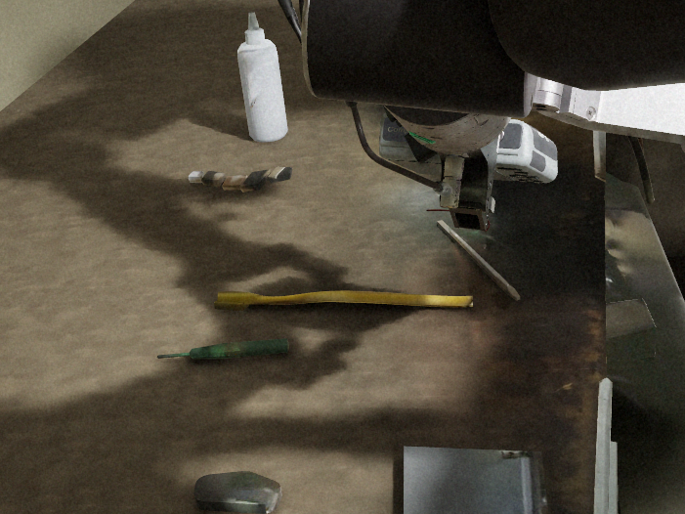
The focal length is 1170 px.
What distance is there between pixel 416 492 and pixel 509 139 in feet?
0.679

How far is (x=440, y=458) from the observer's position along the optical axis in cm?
67.7

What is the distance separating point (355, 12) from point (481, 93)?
2.08 inches

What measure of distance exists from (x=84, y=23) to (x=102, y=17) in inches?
2.64

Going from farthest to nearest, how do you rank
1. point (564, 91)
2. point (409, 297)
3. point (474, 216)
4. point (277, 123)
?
1. point (277, 123)
2. point (409, 297)
3. point (474, 216)
4. point (564, 91)

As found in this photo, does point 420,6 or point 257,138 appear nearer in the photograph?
point 420,6

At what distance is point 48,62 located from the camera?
163.1cm

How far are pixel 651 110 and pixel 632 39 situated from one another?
6.07 inches

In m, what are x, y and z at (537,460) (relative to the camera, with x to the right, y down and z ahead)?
(0.111, 0.116, 0.665)

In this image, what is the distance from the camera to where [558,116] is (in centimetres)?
49.3

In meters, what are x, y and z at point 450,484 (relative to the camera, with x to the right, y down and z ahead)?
(0.061, 0.127, 0.656)

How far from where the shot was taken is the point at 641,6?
333 millimetres

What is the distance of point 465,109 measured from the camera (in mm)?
426

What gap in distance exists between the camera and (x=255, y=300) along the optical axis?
0.871 m

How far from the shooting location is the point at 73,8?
1710 millimetres

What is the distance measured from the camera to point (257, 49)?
1.129 m
